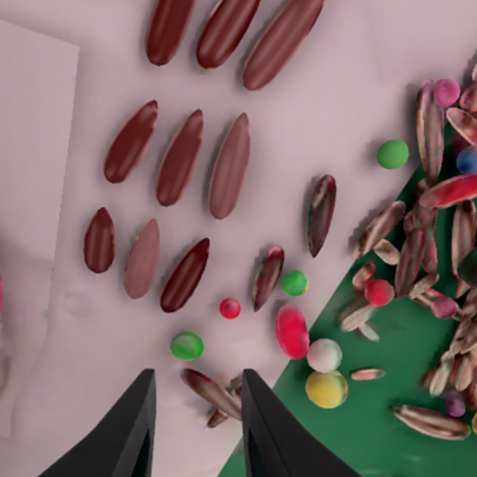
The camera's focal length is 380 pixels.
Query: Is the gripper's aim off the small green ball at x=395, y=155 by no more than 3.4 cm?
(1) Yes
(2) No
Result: (2) No
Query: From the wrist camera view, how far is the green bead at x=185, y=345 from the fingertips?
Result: 1.8 cm.
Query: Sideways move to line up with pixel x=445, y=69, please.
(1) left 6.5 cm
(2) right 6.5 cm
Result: (2) right 6.5 cm
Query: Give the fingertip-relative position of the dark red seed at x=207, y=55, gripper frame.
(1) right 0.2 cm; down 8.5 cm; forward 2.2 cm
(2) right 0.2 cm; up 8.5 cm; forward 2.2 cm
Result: (2) right 0.2 cm; up 8.5 cm; forward 2.2 cm
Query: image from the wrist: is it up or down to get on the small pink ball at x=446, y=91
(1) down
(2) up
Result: (2) up
